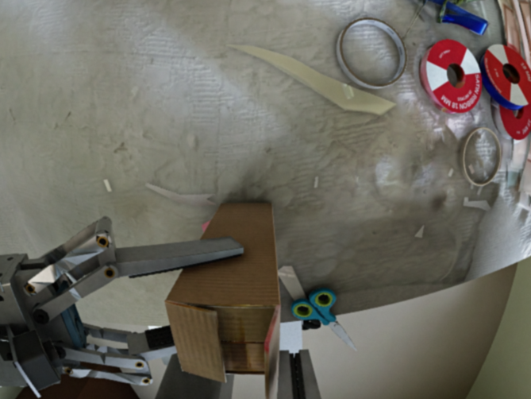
(1) With respect to the gripper, is the cream strip at x=340, y=92 located on the left or on the right?
A: left
B: right
Solution: B
(2) Could you work out how far sideways the hand needs to shift to line up with the loose blue ribbon at x=462, y=18?
A: right by 23.7 centimeters
B: left by 23.7 centimeters
Solution: A
(3) How far must the end effector travel sideways and vertically to aim directly at the thin beige ring at x=494, y=137?
A: left by 30.0 centimeters / down by 11.6 centimeters
B: right by 30.0 centimeters / down by 11.6 centimeters
C: right by 30.0 centimeters / up by 11.6 centimeters
D: left by 30.0 centimeters / up by 11.6 centimeters
Solution: C
(4) left/right distance from the fingertips to point x=198, y=219
A: left by 9.3 centimeters
B: right by 9.3 centimeters
Solution: A
(5) what's the side-to-side gap from the fingers to the brown cardboard box at x=221, y=295
A: left by 3.6 centimeters
B: right by 3.6 centimeters
Solution: A
